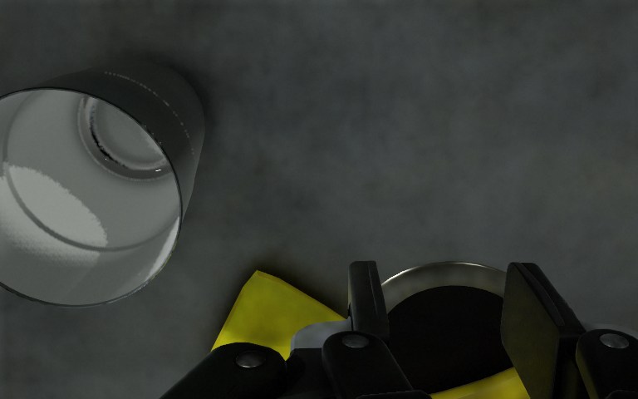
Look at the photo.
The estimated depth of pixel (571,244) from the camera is 30.9 centimeters.
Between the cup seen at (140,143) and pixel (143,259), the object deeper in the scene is the cup seen at (140,143).
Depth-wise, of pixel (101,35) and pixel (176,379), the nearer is pixel (101,35).
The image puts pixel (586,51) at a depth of 28.0 centimeters.
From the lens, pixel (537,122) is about 29.0 centimeters away.
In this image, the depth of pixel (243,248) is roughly 30.8 centimeters.
